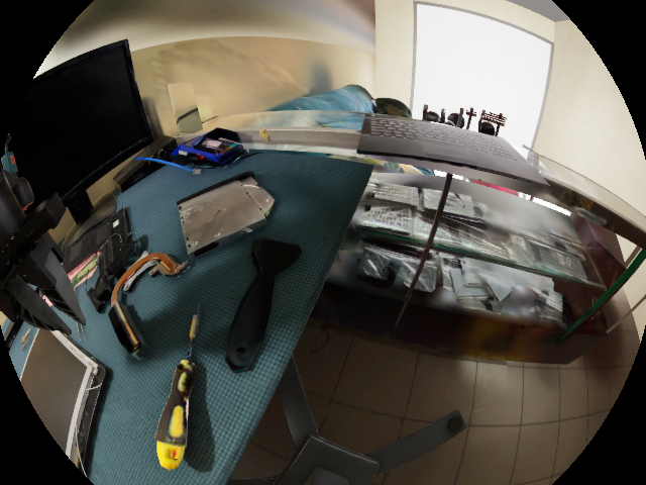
Find which of the surface at (85, 224) and the black plastic scraper at (273, 252) lies farther from the camera.
Answer: The surface at (85, 224).
In terms of distance to the camera, which is greater: the yellow black screwdriver at (169, 442) or the laptop lid at (100, 377)?
Answer: The laptop lid.
Of the two, the silver optical drive at (224, 207) and the blue electronic box at (212, 155), which is closest to the camera?
Answer: The silver optical drive.
Which is the more distant of the copper heatsink pipe at (132, 274) and the grey keyboard at (414, 137)?
Answer: The grey keyboard.
Determine whether the surface at (86, 239) or the surface at (180, 368) is closer to the camera.
Answer: The surface at (180, 368).
